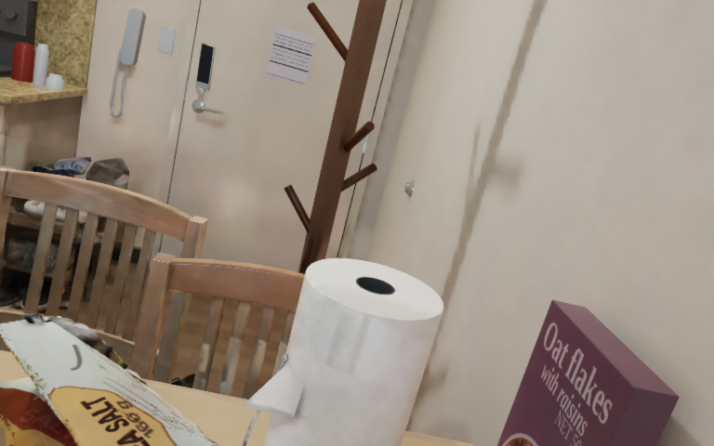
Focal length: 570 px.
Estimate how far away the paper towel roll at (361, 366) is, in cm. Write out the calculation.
Actual size ≈ 13.5 cm
Edges: (288, 344), (419, 385)
Apparent size = √((419 - 288)² + (385 - 344)²) = 137 px
Distance = focal length × actual size / apparent size = 570 × 13.5 / 137 = 56.2 cm
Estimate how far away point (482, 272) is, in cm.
110.8
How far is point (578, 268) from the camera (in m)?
0.735
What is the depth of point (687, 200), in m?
0.554
